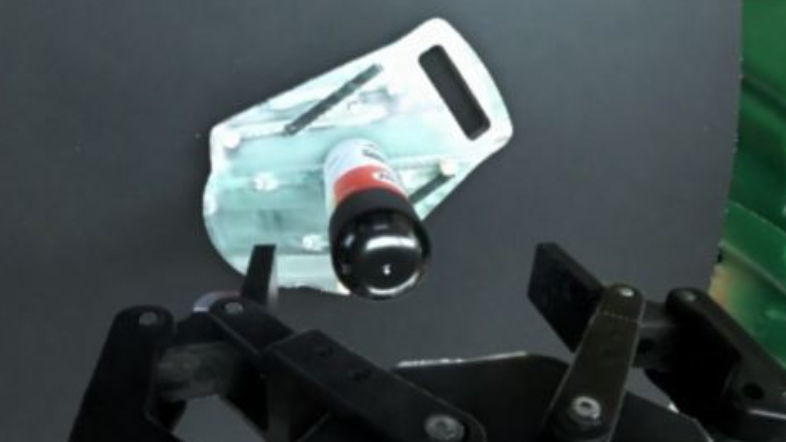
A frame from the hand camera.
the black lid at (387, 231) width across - 5 cm
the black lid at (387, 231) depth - 23 cm
